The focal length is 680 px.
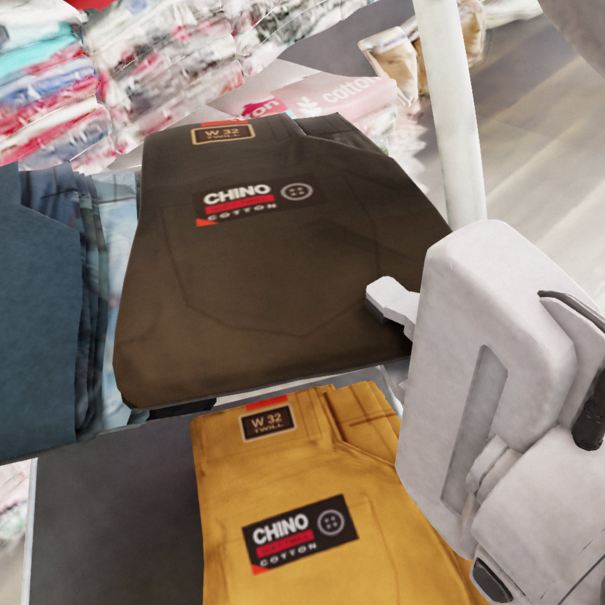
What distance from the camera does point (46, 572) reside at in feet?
2.00

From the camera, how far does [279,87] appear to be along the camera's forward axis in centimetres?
145.7

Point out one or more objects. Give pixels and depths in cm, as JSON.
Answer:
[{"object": "dark folded pants", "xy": [296, 249], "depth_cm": 40.5}]

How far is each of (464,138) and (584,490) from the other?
0.24m

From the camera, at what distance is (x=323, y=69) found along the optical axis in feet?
6.33

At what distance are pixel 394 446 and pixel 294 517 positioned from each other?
0.330ft

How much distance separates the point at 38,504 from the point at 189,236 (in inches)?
15.11

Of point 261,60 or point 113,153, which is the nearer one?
point 113,153

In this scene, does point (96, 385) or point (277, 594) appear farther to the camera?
point (277, 594)

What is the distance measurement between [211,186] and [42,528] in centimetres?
38.9

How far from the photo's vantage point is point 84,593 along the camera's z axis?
1.951ft

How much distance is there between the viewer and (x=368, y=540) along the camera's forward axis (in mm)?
501

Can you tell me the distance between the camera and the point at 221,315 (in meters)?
0.37

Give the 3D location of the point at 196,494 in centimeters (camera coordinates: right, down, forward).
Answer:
(-10.1, 18.3, 64.9)

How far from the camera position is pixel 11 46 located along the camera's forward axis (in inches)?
32.41

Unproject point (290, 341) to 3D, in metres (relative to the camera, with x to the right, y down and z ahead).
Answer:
(-0.006, 0.021, 0.358)

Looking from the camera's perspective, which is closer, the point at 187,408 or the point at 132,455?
the point at 187,408

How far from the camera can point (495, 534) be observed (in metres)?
0.29
